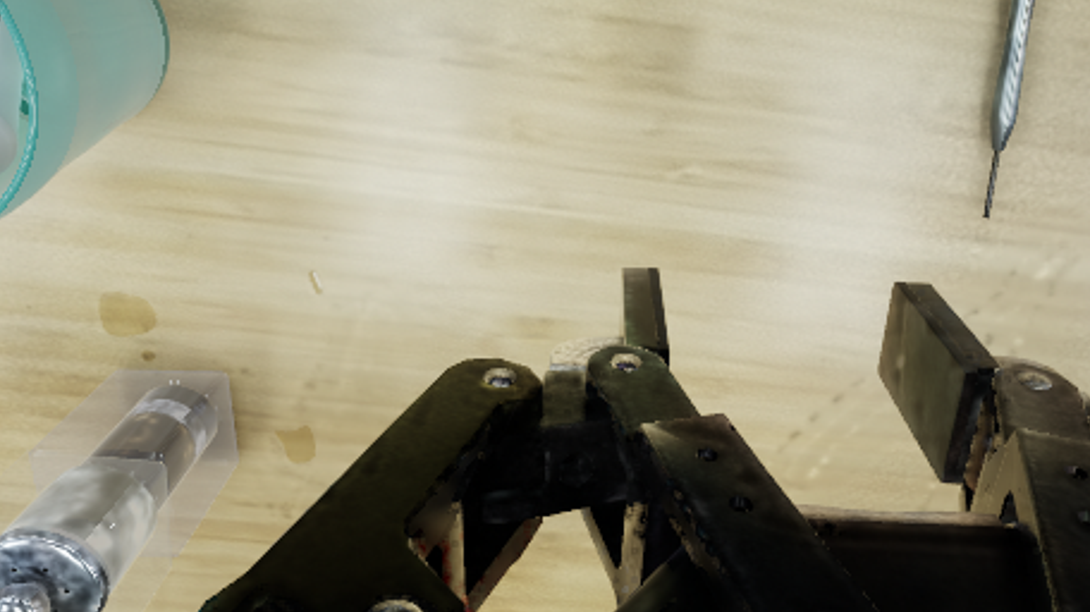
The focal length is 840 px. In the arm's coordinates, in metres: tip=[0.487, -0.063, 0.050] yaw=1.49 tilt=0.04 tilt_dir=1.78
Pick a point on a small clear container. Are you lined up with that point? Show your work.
Small clear container: pixel (70, 562)
Where the gripper would land: (702, 185)
Gap right in the image ≈ -0.162 m
Gap up in the image ≈ -0.079 m
Image right, in the arm's axes = (cos(yaw), sin(yaw)) = (cos(1.49), sin(1.49)) = (0.081, 0.997)
Image up, in the arm's axes = (-sin(yaw), cos(yaw)) = (-0.997, 0.081)
Move = gap right * image right + gap up * image up = -0.162 * (0.081, 0.997) + (-0.079) * (-0.997, 0.081) = (0.066, -0.168) m
Target = tip + move = (0.487, -0.063) + (0.066, -0.168) = (0.553, -0.231) m
Distance to move = sqrt(0.066^2 + (-0.168)^2) = 0.180 m
Lined up (within 0.02 m)? 0.180 >= 0.02, so no
